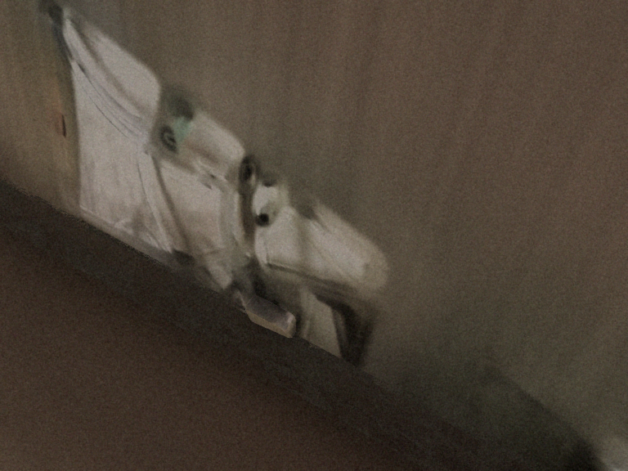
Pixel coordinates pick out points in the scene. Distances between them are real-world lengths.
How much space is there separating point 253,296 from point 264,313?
0.013 meters

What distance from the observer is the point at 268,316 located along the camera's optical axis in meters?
0.316

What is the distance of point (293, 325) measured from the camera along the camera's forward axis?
0.318 meters

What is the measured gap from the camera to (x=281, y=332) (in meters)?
0.319

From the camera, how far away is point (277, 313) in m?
0.316

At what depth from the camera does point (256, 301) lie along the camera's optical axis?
0.323 meters

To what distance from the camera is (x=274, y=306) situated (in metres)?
0.319

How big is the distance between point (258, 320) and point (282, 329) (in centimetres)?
1.7

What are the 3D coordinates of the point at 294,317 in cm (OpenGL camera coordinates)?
(-0.9, -3.9, -31.7)

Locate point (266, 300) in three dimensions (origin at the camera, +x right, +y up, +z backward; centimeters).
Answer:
(-2.3, -3.1, -32.2)

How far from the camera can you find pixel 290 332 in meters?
0.318

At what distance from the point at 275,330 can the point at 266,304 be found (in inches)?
0.54

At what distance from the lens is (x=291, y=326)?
31.7 cm

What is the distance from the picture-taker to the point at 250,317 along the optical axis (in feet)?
1.078

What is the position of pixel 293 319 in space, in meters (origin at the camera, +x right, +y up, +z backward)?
(-0.010, -0.040, -0.317)
